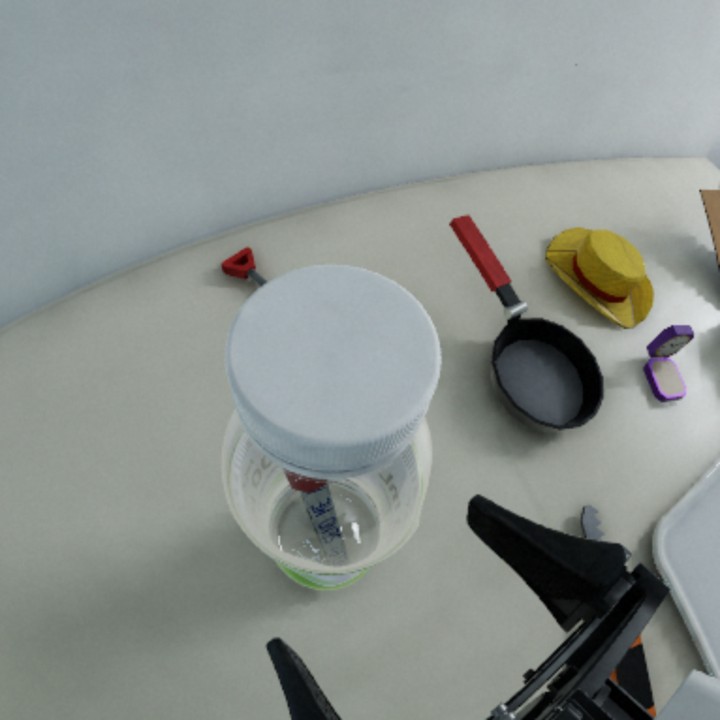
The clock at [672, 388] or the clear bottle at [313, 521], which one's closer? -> the clear bottle
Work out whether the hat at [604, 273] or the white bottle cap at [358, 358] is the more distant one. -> the hat
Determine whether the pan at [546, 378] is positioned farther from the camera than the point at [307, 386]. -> yes
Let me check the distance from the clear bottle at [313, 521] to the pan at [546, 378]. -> 0.297 m
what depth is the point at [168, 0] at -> 0.204 m
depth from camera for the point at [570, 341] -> 0.352 m
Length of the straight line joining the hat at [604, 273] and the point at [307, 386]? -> 0.405 m
